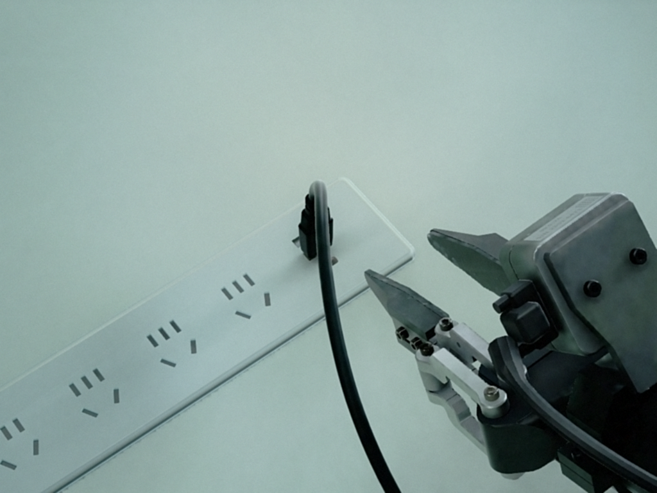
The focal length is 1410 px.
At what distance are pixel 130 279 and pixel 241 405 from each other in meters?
0.088

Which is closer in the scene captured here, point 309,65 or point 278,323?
point 278,323

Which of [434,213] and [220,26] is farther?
[220,26]

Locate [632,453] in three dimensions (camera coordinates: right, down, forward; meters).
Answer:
(0.099, 0.067, 0.459)

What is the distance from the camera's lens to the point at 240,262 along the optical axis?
0.676 m

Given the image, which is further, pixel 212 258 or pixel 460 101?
pixel 460 101

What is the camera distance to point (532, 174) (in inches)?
27.82

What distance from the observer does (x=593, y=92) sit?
28.95 inches

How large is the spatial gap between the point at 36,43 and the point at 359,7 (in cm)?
17.6

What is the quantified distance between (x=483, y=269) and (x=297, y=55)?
0.225m

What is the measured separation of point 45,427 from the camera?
629mm

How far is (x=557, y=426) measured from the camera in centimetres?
42.8

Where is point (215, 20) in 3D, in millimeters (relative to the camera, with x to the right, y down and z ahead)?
(-61, -123, 766)

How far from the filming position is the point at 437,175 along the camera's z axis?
70.7cm

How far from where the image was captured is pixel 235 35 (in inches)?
29.92

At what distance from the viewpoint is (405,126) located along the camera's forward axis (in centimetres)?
72.5

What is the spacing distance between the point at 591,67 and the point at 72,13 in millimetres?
282

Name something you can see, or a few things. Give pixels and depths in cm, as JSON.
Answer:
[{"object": "black usb cable", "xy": [375, 456], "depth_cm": 51.0}]
